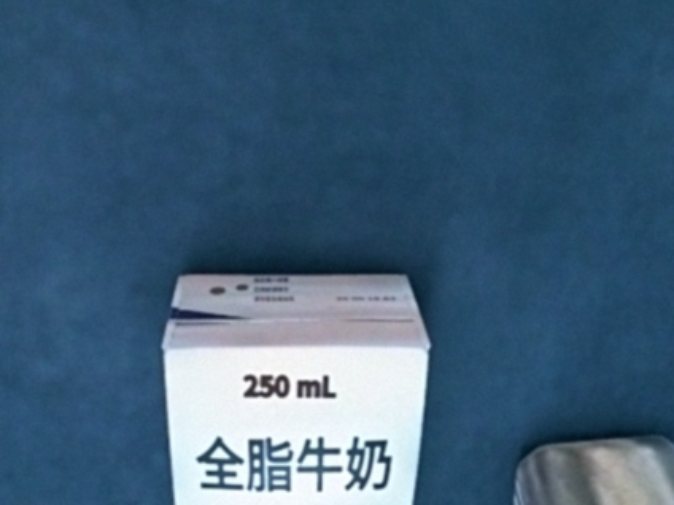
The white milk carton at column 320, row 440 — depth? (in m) 0.20 metres
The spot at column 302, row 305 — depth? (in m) 0.21 metres
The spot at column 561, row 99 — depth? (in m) 0.21 metres
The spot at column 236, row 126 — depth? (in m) 0.21 metres
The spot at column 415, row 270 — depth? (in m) 0.23 metres
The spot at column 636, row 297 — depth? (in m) 0.24 metres
